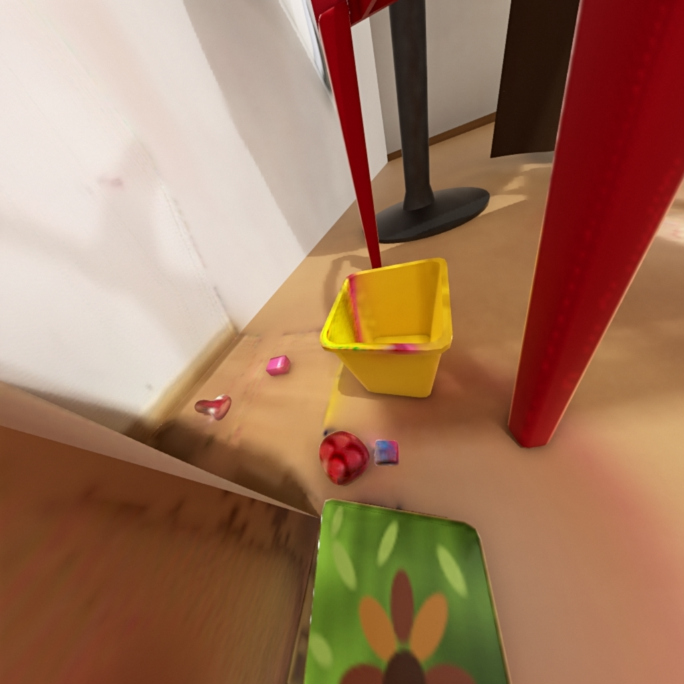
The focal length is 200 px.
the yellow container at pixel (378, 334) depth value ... 0.335 m
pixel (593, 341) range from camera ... 0.120 m
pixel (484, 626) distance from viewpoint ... 0.103 m
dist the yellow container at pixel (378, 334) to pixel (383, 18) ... 2.247 m
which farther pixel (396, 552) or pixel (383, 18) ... pixel (383, 18)
